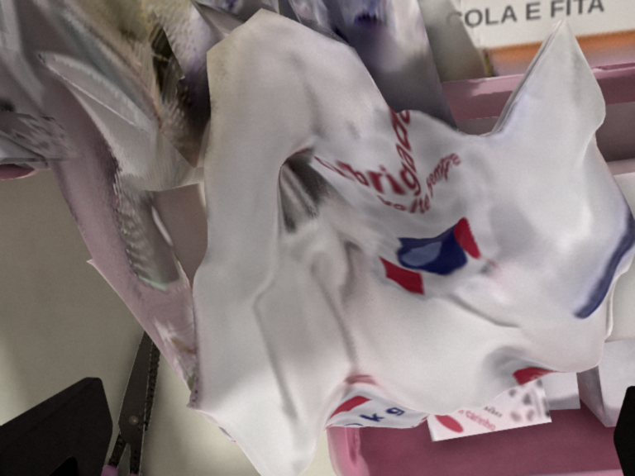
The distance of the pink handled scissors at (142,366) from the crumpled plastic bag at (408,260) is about 187 mm.
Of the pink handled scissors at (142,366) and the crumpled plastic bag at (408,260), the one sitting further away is the pink handled scissors.
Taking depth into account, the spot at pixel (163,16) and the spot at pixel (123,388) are 209 mm apart.
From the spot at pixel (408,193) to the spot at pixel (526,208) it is 37 mm.
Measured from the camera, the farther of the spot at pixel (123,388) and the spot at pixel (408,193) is the spot at pixel (123,388).
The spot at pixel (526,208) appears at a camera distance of 151 mm.
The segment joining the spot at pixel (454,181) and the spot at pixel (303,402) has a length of 71 mm.
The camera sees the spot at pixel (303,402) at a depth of 156 mm.
